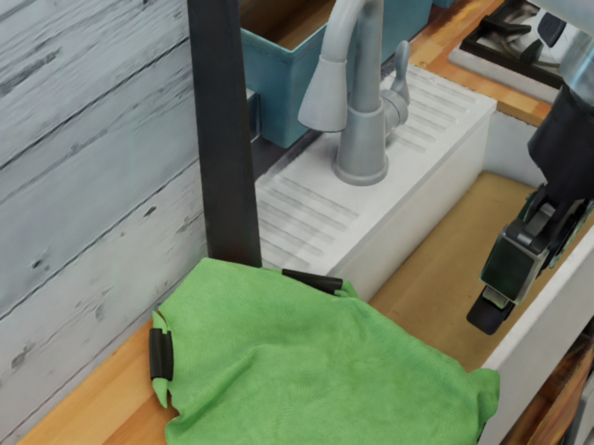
<question>Say whether the grey faucet near (329, 89) sits closer to the lens than the spot at (339, 162) does.</question>
<answer>yep</answer>
<question>Is the camera more than 190 centimetres away from the tap lever near (401, 86)?</question>
<answer>nope</answer>
<question>Looking at this photo, what's the depth of the spot at (212, 326)?</question>
<answer>89.1 centimetres</answer>
<question>Give the 3D distance separating the grey faucet near (329, 89) and the tap lever near (401, 86).</question>
<answer>17.3 centimetres</answer>
<question>Is the separation between the spot at (50, 251) and the camera under 100 centimetres?</question>
<answer>yep</answer>
<question>Which has more distance from the camera: the spot at (295, 5) or the spot at (348, 25)?</question>
<answer>the spot at (295, 5)</answer>
